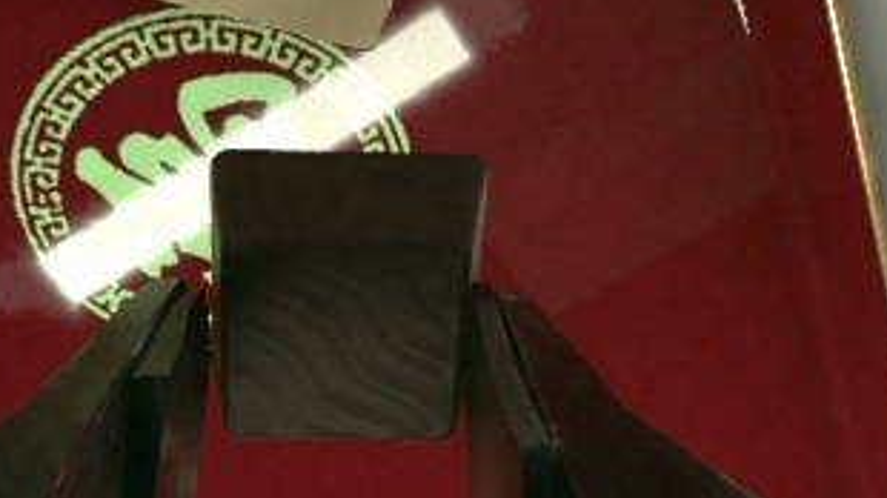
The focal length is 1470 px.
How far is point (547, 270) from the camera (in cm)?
21.4
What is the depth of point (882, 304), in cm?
19.8
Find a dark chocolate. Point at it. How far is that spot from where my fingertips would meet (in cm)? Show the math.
Where the fingertips would meet: at (339, 266), depth ≈ 14.2 cm
Dark chocolate: at (347, 250), depth ≈ 13.6 cm
Ahead = object depth − fingertip depth = 13.6 − 14.2 = -0.6 cm
Right of the fingertips ≈ 0.1 cm
Down from the fingertips ≈ -0.2 cm
Distance = √(ahead² + right² + down²) = √((-0.6)² + 0.1² + (-0.2)²) = 0.6 cm
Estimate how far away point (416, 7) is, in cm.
19.3
